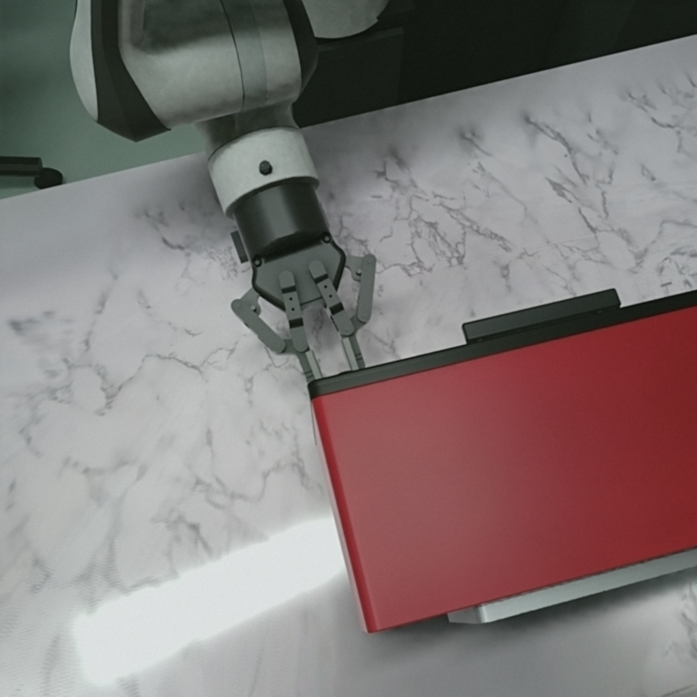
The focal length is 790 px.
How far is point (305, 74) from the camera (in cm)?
61.1
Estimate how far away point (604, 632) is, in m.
0.697
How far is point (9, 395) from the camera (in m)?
0.764
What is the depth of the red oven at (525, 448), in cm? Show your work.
Actual span ~ 21.6 cm
Edge pixels: (493, 315), (563, 601)
Span in pixels = sqrt((563 - 493)**2 + (601 - 315)**2) = 294 px
Depth = focal length * actual span / span in pixels = 790 * 21.6 / 294 = 58.0 cm
